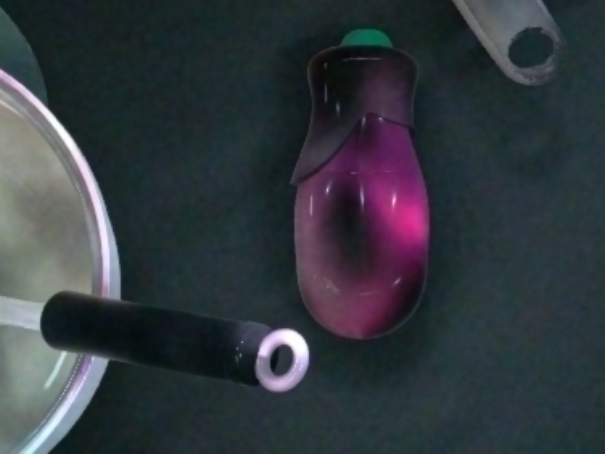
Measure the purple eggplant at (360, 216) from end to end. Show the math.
Actual size ≈ 7.6 cm
Edges: (347, 35), (370, 337)
Size in the image = √((370 − 347)² + (337 − 35)²) = 303 px
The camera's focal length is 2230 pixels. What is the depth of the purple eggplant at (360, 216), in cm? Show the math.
Distance from the camera = focal length × actual size ÷ size in the image = 2230 × 7.6 ÷ 303 = 55.9 cm
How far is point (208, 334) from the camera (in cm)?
47.4
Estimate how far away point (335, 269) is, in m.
0.539
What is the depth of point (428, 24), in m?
0.581
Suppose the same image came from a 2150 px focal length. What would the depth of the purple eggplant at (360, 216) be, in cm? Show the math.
Distance from the camera = focal length × actual size ÷ size in the image = 2150 × 7.6 ÷ 303 = 53.9 cm
